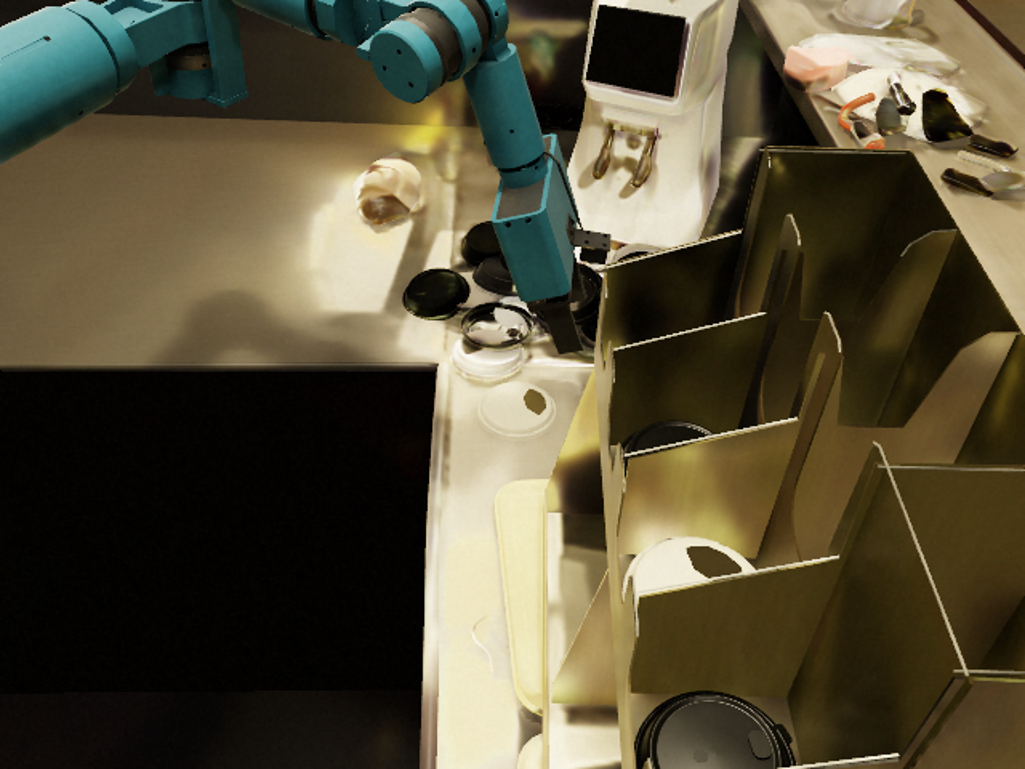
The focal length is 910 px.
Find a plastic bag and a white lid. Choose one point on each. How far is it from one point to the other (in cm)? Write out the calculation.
Plastic bag: pixel (926, 60), depth ≈ 101.1 cm
White lid: pixel (505, 418), depth ≈ 101.1 cm
Offset across the image ≈ 61.5 cm
Depth offset = 101.1 − 101.1 = 0.0 cm
Total distance = √(offset across the image² + depth offset²) = √(61.5² + 0.0²) = 61.5 cm
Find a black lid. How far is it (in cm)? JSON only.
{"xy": [482, 274], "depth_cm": 118.3}
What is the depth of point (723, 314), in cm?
73.5
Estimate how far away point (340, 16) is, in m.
0.695
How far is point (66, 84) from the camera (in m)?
0.686
